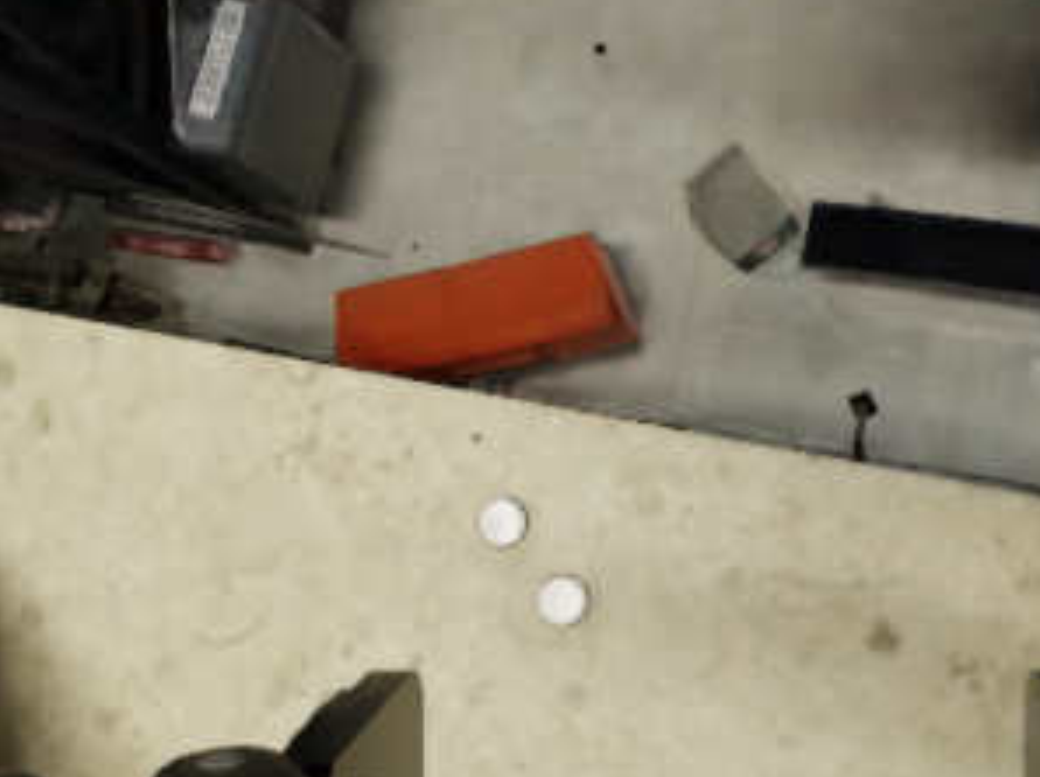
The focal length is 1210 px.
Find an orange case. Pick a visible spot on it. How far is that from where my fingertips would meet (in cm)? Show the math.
Where the fingertips would meet: at (719, 730), depth ≈ 15.9 cm
Orange case: at (548, 288), depth ≈ 126.2 cm
Ahead = object depth − fingertip depth = 126.2 − 15.9 = 110.3 cm
Right of the fingertips ≈ -15.5 cm
Down from the fingertips ≈ -13.3 cm
Straight-line distance = √(ahead² + right² + down²) = √(110.3² + (-15.5)² + (-13.3)²) = 112.2 cm
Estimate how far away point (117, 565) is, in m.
0.384
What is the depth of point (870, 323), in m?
1.285
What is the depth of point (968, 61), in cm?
130.5
